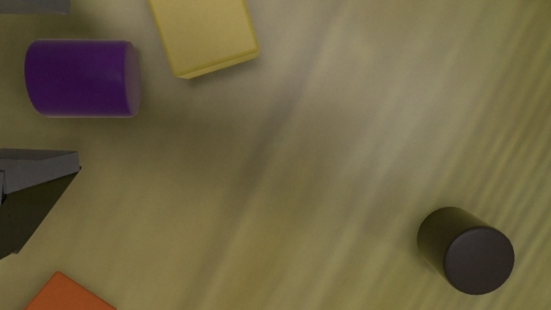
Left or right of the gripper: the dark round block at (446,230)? From what I can see, right.
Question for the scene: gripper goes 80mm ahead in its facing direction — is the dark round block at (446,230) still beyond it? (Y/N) N.
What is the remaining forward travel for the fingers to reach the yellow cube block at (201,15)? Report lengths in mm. That'd be 19mm.
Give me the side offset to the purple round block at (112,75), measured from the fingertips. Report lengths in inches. 0.7in right, roughly.
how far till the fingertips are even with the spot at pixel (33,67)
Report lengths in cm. 1.4cm.
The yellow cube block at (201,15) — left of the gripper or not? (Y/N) N.
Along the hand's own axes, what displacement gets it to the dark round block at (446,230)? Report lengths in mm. It's 138mm right, 55mm down and 39mm forward.
